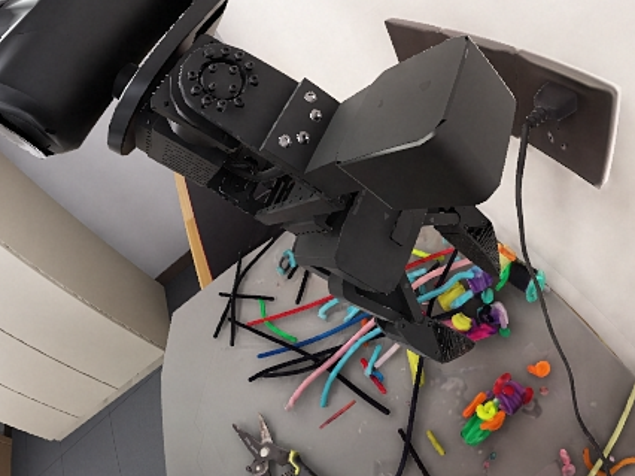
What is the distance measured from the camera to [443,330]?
235 mm

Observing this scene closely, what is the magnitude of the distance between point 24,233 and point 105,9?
141.6 cm

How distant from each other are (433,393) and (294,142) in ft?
1.026

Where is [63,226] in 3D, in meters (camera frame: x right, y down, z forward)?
(-1.179, -0.083, 1.360)

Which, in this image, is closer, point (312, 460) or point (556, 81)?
point (556, 81)

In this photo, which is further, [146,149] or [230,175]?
[230,175]

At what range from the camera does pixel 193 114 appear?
128 mm

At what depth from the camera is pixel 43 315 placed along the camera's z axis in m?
1.129

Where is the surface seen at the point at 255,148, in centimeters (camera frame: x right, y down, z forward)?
(-2.4, -3.5, 13.5)

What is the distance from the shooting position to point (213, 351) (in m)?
0.505

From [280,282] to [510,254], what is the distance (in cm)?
32.7

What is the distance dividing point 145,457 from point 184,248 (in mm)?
1148

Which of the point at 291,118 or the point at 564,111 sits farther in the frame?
the point at 564,111

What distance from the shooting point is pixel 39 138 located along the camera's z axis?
5.44 inches

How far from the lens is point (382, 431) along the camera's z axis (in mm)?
333

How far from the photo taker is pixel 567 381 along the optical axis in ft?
0.925

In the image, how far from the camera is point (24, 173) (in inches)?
49.36
